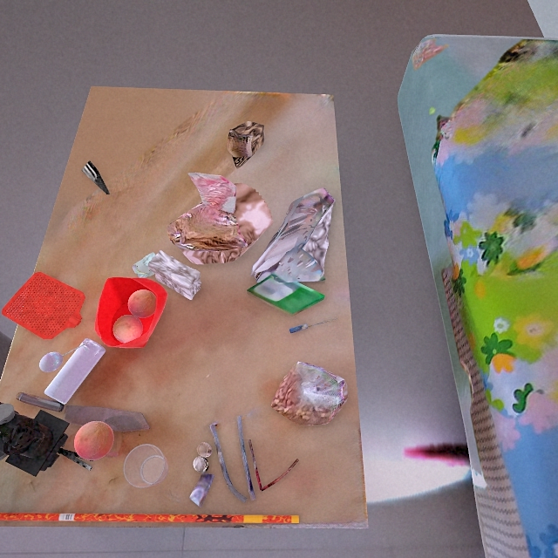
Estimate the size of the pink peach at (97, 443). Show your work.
Actual span ≈ 7.4 cm
Edges: (81, 427), (107, 453)
Span in pixels = sqrt((107 - 81)^2 + (453 - 427)^2) = 37 px
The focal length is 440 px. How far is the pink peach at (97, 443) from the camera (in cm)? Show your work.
Depth = focal length * actual span / span in pixels = 440 * 7.4 / 37 = 88.0 cm
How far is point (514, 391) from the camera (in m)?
1.06
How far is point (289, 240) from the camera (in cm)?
114.2
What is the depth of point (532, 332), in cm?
110.9
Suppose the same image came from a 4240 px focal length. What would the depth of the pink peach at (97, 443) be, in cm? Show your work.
Depth = focal length * actual span / span in pixels = 4240 * 7.4 / 37 = 848.0 cm
